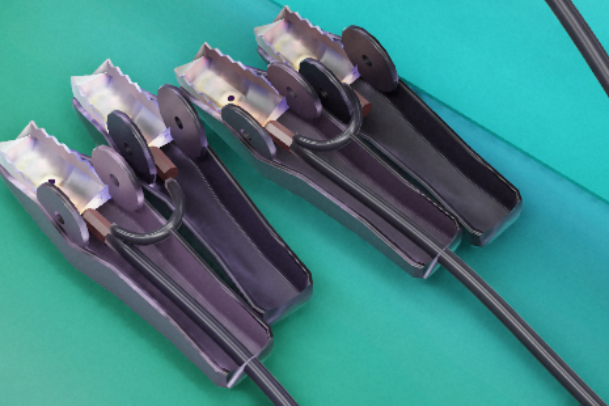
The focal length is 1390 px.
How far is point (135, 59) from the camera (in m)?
0.519
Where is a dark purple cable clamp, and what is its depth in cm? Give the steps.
Location: (231, 295)
Opposite edges: (117, 298), (244, 191)
Span in pixels = √((244 - 117)² + (298 - 191)²) = 166 px
Actual span ≈ 5.3 cm
Depth = focal length × actual span / span in pixels = 1390 × 5.3 / 166 = 44.4 cm
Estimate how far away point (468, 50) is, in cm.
52.1
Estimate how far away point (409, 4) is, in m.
0.537
